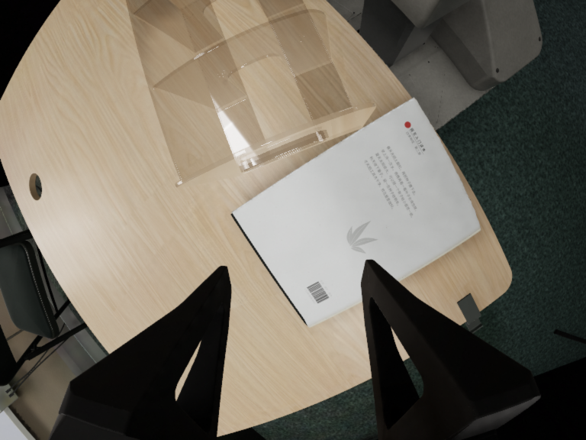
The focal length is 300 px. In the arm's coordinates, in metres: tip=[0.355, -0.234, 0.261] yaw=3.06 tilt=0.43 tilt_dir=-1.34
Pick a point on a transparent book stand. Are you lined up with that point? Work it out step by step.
Transparent book stand: pixel (212, 108)
Spot straight below the gripper: (319, 209)
Error right in the picture ~ -0.113 m
Error up in the picture ~ 0.102 m
Picture right, in the arm's axes = (cos(yaw), sin(yaw)) = (cos(3.06), sin(3.06)) = (-0.997, 0.082)
Picture up, in the arm's axes = (-sin(yaw), cos(yaw)) = (-0.082, -0.997)
Move = error right * picture right + error up * picture up = -0.113 * (-0.997, 0.082) + 0.102 * (-0.082, -0.997) = (0.104, -0.111) m
Goal = tip + move = (0.355, -0.234) + (0.104, -0.111) = (0.459, -0.345) m
Distance to move = sqrt(0.104**2 + (-0.111)**2) = 0.152 m
Lined up (within 0.02 m)? 0.152 >= 0.02, so no
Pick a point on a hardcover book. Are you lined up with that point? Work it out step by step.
Hardcover book: pixel (298, 227)
Spot straight below the gripper: (319, 209)
Error right in the picture ~ -0.020 m
Error up in the picture ~ -0.018 m
Picture right, in the arm's axes = (cos(yaw), sin(yaw)) = (cos(3.06), sin(3.06)) = (-0.997, 0.082)
Picture up, in the arm's axes = (-sin(yaw), cos(yaw)) = (-0.082, -0.997)
Move = error right * picture right + error up * picture up = -0.020 * (-0.997, 0.082) + (-0.018) * (-0.082, -0.997) = (0.021, 0.016) m
Goal = tip + move = (0.355, -0.234) + (0.021, 0.016) = (0.376, -0.218) m
Distance to move = sqrt(0.021**2 + 0.016**2) = 0.026 m
Lined up (within 0.02 m)? 0.026 >= 0.02, so no
